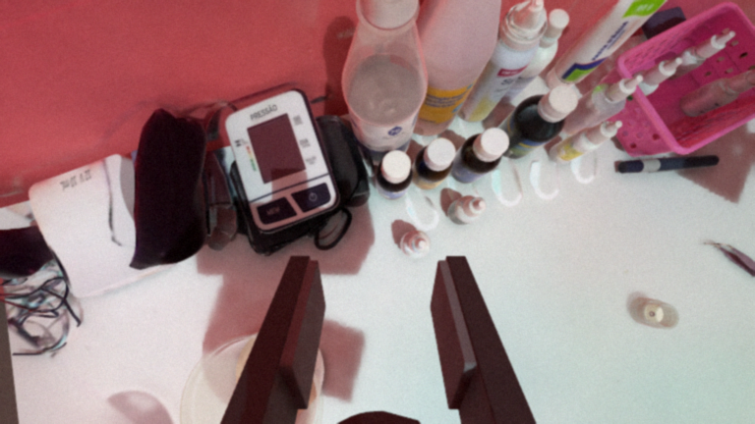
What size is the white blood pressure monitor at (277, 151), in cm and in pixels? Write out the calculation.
True span ≈ 13.6 cm
Opposite edges: (261, 100), (301, 221)
Span in pixels = √((301 - 261)² + (221 - 100)²) = 127 px
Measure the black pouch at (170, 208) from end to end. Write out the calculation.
True span ≈ 14.0 cm
Opposite edges: (169, 263), (172, 111)
Span in pixels = √((172 - 169)² + (263 - 111)²) = 152 px
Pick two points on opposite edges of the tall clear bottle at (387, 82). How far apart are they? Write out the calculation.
True span ≈ 6.4 cm
Opposite edges: (342, 82), (427, 82)
Span in pixels = 427 - 342 = 85 px
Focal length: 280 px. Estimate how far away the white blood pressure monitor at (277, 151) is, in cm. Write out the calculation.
Distance = focal length · true span / span in pixels = 280 · 13.6 / 127 = 30.0 cm
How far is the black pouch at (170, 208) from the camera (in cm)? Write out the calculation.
Distance = focal length · true span / span in pixels = 280 · 14.0 / 152 = 25.8 cm
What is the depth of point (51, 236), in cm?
28.5
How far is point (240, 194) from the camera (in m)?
0.309
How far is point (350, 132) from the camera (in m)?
0.306
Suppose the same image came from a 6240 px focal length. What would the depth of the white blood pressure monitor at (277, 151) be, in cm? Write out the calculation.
Distance = focal length · true span / span in pixels = 6240 · 13.6 / 127 = 668.2 cm
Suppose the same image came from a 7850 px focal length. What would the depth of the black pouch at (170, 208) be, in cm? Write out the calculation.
Distance = focal length · true span / span in pixels = 7850 · 14.0 / 152 = 723.0 cm
